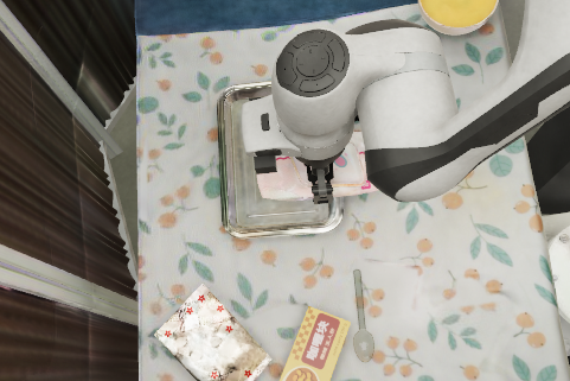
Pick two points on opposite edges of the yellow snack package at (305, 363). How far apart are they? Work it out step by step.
True size ≈ 6.2 cm
Opposite edges: (289, 357), (331, 374)
Apparent size = √((331 − 289)² + (374 − 357)²) = 45 px
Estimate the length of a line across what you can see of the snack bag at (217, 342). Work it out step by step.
True size ≈ 10.1 cm
Opposite edges: (187, 371), (239, 322)
Apparent size = √((239 − 187)² + (371 − 322)²) = 71 px
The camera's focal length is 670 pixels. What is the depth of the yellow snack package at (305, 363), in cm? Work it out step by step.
Distance from the camera = focal length × true size ÷ apparent size = 670 × 6.2 ÷ 45 = 92.3 cm
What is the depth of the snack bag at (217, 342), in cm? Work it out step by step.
Distance from the camera = focal length × true size ÷ apparent size = 670 × 10.1 ÷ 71 = 95.3 cm
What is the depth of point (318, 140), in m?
0.732
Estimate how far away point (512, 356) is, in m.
0.919
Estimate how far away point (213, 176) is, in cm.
106.9
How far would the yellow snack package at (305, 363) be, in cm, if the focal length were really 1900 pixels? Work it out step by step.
Distance from the camera = focal length × true size ÷ apparent size = 1900 × 6.2 ÷ 45 = 261.8 cm
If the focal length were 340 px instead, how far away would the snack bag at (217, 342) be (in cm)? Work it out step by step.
Distance from the camera = focal length × true size ÷ apparent size = 340 × 10.1 ÷ 71 = 48.4 cm
